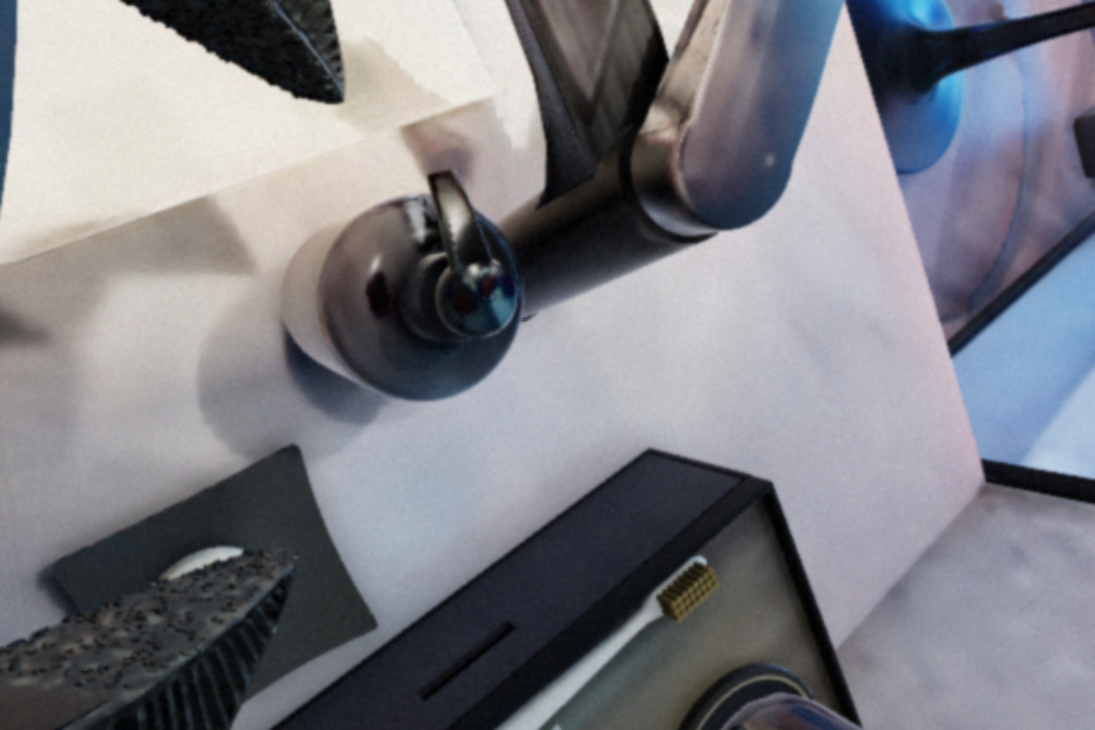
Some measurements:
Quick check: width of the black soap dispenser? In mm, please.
81 mm
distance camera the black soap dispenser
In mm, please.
241 mm
